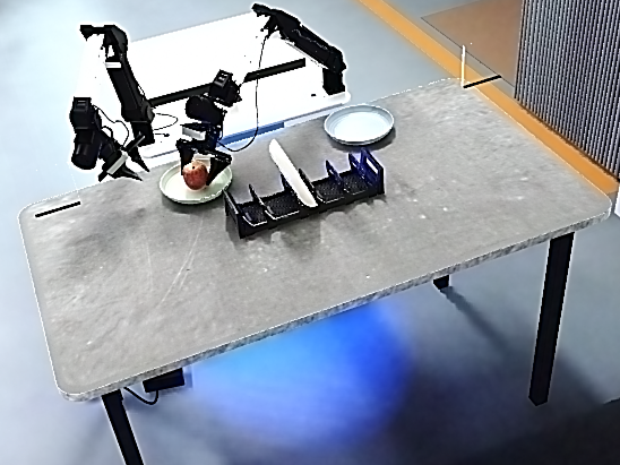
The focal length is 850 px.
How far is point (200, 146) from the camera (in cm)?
228.1
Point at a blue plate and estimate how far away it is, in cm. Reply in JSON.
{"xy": [376, 125], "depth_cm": 243.9}
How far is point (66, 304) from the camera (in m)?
2.027
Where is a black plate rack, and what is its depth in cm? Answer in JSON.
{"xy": [336, 184], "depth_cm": 223.5}
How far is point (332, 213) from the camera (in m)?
2.164
